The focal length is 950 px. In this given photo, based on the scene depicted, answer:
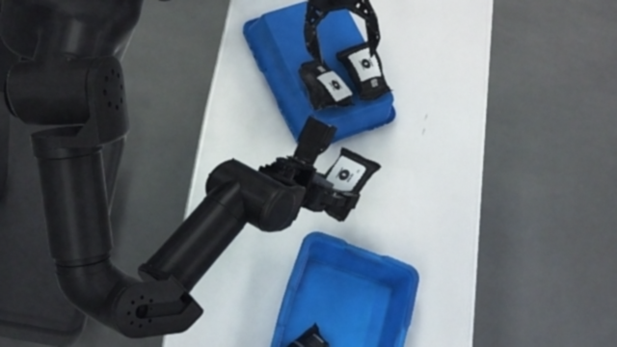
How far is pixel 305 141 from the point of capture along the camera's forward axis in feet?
5.09

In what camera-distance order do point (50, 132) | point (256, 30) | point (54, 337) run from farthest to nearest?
point (54, 337), point (256, 30), point (50, 132)

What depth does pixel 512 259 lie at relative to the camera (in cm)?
285.5

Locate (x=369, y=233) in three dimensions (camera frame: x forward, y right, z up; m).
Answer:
(1.916, 0.124, -0.122)

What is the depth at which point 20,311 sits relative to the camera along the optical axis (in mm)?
2162

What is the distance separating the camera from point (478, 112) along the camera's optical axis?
209.4cm

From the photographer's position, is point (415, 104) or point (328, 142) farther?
point (415, 104)

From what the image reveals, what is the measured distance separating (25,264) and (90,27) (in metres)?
1.11

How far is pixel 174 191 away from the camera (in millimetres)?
2658

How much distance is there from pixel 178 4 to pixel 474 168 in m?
1.24

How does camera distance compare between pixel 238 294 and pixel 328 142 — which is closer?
pixel 328 142

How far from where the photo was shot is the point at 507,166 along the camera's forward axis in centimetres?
297.3

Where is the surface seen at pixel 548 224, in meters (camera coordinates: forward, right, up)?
(2.933, 0.742, -0.157)

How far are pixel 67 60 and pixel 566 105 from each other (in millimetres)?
2231

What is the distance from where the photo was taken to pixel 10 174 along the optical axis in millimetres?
2271

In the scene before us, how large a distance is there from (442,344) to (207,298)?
47.4 centimetres

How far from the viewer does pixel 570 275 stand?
2887 millimetres
